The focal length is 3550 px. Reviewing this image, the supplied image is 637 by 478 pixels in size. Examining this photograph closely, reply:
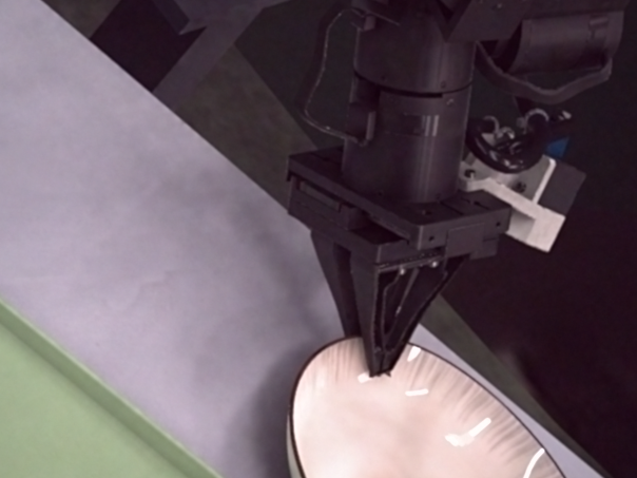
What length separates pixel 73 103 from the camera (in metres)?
1.793

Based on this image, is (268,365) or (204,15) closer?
(268,365)

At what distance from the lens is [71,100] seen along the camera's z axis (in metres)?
1.794

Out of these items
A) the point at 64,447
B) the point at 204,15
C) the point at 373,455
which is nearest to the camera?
the point at 64,447

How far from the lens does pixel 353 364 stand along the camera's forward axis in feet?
5.753

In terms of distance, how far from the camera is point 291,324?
178.4 centimetres

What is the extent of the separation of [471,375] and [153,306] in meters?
0.198

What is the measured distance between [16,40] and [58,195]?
0.100 m

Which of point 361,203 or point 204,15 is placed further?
point 204,15

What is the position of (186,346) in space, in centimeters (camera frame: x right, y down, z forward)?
(-6.4, 5.2, 172.8)

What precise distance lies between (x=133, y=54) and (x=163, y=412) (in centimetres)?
37.8

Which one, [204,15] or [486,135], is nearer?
[486,135]

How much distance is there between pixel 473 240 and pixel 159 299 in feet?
0.521

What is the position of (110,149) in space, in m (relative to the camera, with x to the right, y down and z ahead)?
(-0.105, -0.045, 1.788)

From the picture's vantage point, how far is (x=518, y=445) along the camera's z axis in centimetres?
179.2

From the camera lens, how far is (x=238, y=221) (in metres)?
1.811

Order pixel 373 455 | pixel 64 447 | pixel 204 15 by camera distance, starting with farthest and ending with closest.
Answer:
pixel 204 15, pixel 373 455, pixel 64 447

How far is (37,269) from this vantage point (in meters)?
1.701

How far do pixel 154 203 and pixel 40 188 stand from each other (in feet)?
0.227

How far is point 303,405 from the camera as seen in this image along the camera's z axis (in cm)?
171.4

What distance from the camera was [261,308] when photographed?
5.834ft

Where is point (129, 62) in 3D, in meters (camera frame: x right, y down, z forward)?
(-0.108, -0.100, 2.020)

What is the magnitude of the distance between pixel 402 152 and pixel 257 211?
152mm
